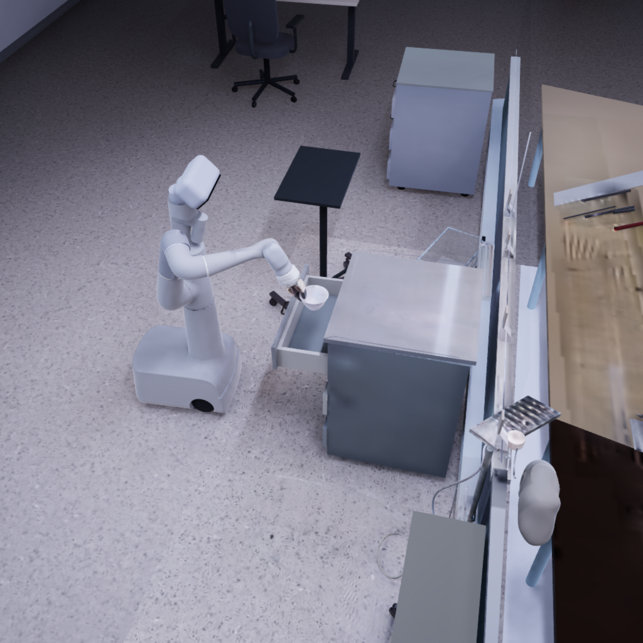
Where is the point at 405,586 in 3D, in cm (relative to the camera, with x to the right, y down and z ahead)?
(26.3, 83.0, 215.6)

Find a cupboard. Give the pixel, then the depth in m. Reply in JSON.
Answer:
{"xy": [443, 553], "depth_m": 2.235}

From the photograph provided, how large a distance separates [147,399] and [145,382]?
12.2 cm

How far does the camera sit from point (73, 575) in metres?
3.00

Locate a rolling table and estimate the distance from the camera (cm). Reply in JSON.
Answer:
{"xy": [303, 176], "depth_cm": 390.3}

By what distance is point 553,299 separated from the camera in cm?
317.8

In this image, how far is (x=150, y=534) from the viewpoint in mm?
3144

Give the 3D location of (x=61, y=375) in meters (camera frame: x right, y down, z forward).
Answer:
(-1.456, 0.300, 3.844)

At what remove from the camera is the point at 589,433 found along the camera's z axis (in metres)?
2.63

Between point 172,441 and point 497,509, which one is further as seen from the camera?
point 172,441

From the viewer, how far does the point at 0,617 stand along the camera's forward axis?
2869 mm

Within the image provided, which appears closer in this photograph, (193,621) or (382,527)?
(193,621)

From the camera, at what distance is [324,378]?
3.83 meters

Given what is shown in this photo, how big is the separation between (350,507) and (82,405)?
154.8 centimetres

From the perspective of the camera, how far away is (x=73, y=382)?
380.7 centimetres

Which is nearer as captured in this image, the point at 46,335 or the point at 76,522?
the point at 76,522

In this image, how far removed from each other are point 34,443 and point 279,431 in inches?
49.05

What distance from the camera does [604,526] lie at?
234.7cm

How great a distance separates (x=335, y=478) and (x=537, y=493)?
51.63 inches

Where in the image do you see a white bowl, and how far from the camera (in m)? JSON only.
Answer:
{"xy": [319, 294], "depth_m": 2.983}
